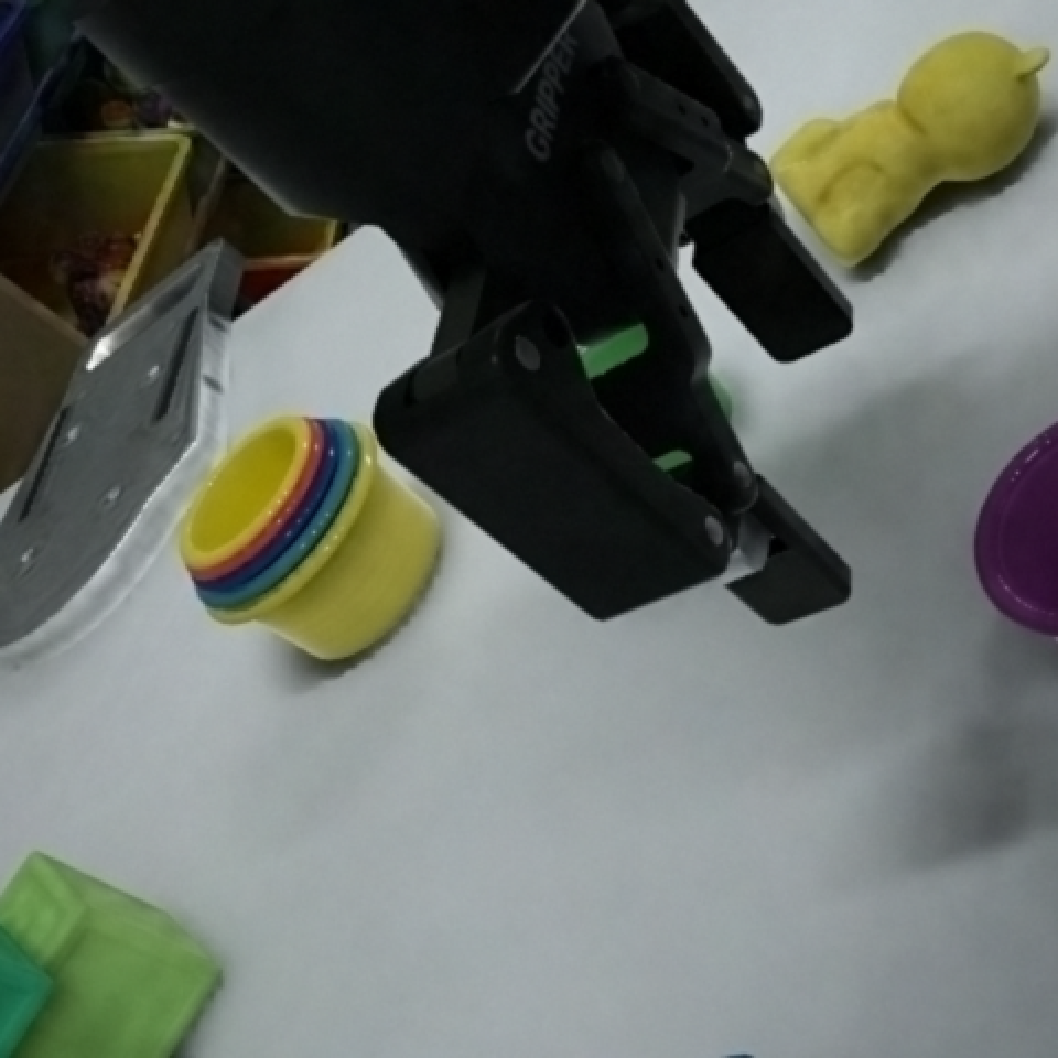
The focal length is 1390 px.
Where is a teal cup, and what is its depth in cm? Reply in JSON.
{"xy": [349, 450], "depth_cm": 48.6}
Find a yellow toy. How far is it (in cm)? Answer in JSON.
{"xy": [968, 111], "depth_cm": 41.2}
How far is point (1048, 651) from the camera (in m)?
0.323
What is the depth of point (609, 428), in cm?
21.6
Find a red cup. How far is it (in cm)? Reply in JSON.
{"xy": [250, 549], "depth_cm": 46.9}
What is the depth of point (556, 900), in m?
0.375
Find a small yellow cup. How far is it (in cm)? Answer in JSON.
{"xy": [221, 519], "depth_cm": 51.4}
